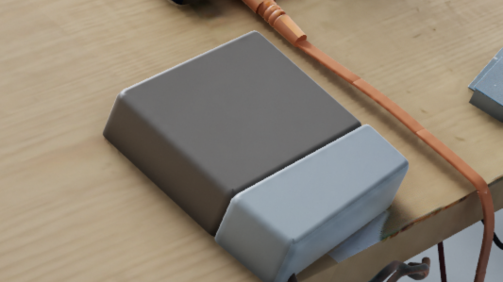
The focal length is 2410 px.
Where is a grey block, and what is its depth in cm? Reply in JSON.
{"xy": [290, 151], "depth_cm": 94.7}
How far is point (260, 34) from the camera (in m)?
1.009
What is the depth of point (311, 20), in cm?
107.5
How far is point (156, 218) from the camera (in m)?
0.923
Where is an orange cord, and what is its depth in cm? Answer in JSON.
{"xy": [270, 12], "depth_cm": 105.5}
